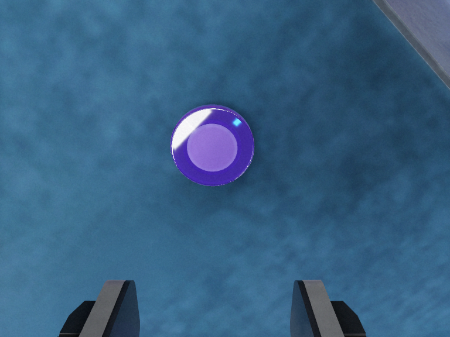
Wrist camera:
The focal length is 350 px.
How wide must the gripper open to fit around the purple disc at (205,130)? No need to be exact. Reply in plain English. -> 3 cm
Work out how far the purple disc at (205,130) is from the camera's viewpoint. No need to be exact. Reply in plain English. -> The camera is 12 cm from the purple disc at (205,130).
